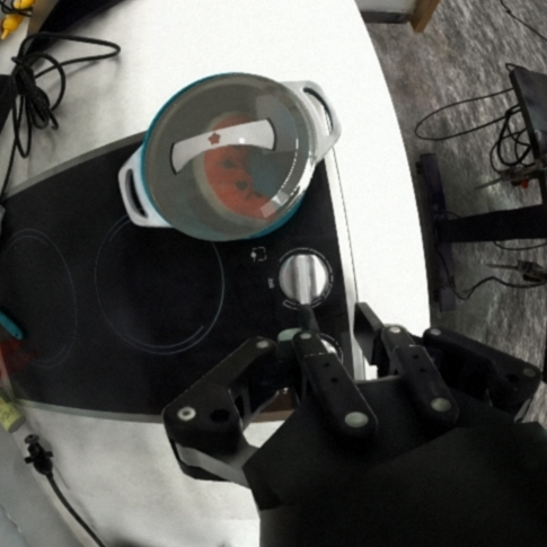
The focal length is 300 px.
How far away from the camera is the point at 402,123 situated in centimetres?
104.7

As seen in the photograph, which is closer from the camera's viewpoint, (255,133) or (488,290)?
(255,133)

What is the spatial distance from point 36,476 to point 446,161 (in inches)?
62.35

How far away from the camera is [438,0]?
0.29 m

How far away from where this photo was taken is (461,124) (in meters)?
1.02

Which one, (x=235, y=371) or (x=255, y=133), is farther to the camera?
(x=255, y=133)

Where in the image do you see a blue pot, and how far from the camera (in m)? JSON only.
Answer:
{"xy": [143, 196], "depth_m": 0.178}

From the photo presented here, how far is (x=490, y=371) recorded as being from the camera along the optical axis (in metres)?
0.09

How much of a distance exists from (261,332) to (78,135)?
298mm

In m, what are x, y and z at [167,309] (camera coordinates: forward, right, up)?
(0.267, -0.099, -0.034)

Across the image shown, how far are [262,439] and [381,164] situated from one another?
291mm

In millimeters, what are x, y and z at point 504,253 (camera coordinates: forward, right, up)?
(1048, 1025, 81)

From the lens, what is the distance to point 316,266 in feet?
0.81

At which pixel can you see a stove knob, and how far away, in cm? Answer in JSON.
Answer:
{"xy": [303, 268], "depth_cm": 23.2}

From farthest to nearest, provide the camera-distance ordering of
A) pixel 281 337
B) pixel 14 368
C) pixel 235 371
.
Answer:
pixel 14 368
pixel 281 337
pixel 235 371

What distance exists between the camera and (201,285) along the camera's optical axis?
0.26 meters

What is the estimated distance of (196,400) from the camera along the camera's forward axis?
8.3 centimetres

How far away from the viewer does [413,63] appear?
1.01 meters

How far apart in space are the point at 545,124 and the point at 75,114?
73.2cm

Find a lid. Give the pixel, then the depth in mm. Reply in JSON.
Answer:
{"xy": [245, 137], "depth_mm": 152}
